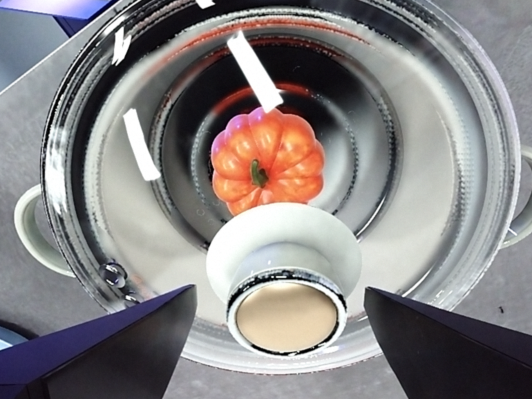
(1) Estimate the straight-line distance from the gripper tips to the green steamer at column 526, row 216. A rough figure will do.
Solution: 6in
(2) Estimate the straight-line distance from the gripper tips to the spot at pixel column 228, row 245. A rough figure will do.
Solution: 1in
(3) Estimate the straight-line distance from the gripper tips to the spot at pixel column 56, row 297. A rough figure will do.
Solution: 15in
